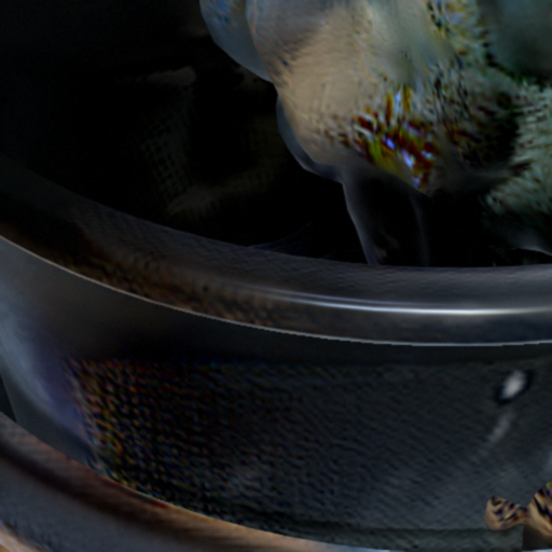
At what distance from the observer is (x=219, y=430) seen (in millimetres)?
390

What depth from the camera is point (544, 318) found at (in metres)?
0.339

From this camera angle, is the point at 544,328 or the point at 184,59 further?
the point at 184,59

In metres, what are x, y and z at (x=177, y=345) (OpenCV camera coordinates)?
(-0.019, 0.013, 0.375)

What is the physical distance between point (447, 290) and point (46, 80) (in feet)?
0.686

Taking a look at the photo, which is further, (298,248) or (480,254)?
(298,248)

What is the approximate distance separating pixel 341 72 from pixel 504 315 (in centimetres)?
8.9

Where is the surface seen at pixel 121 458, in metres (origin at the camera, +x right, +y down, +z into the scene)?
(-0.033, 0.039, 0.418)

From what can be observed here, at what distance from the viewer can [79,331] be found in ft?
1.288

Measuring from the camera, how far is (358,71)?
40.6 centimetres

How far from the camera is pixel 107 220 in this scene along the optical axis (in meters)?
0.355

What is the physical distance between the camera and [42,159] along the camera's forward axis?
0.524 metres

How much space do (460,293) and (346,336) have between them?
0.022 m

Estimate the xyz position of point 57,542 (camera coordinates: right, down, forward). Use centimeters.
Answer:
(-4.4, 5.4, 39.5)

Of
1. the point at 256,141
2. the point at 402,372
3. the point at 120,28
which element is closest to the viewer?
the point at 402,372

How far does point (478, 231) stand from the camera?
0.404 meters

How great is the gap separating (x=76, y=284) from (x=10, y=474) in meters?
0.051

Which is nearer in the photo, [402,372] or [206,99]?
[402,372]

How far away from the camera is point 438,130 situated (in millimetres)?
387

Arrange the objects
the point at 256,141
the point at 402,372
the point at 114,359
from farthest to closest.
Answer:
1. the point at 256,141
2. the point at 114,359
3. the point at 402,372

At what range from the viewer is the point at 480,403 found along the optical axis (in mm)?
370

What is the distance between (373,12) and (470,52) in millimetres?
31

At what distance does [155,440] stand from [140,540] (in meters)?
0.023
